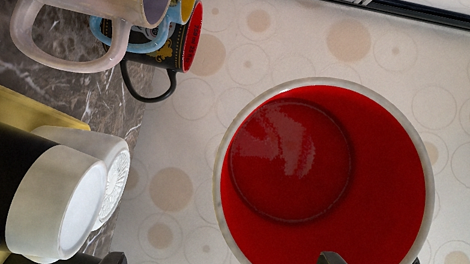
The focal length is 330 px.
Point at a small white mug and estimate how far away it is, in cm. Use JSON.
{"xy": [280, 195], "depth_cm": 19.7}
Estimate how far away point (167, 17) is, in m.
0.34
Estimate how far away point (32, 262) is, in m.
0.33
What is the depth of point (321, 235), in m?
0.17
